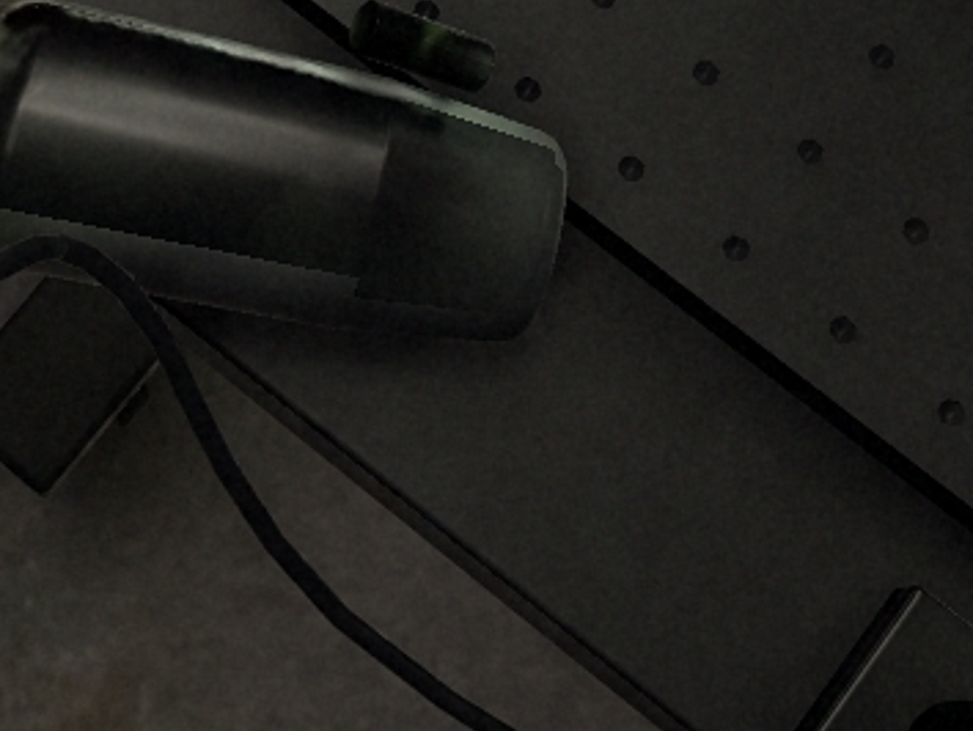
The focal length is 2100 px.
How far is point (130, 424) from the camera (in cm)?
115.2
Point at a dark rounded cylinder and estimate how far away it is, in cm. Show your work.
Pixel: (59, 108)
Endpoints: (226, 307), (284, 52)
Apparent size = sqrt((284 - 226)**2 + (307 - 52)**2) = 262 px
Real size ~ 4.8 cm
Depth = focal length * real size / apparent size = 2100 * 4.8 / 262 = 38.5 cm
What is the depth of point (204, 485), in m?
1.145
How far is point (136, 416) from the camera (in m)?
1.153
